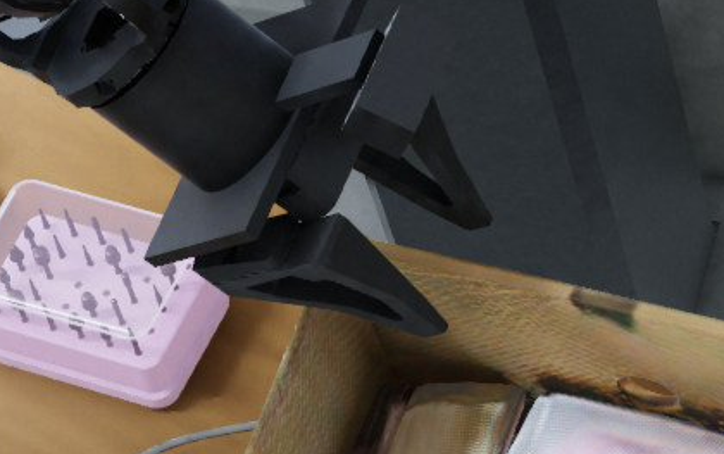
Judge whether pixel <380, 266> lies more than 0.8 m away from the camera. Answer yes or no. Yes
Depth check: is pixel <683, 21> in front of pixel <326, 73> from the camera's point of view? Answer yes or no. No
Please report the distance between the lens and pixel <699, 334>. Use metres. 1.82 m
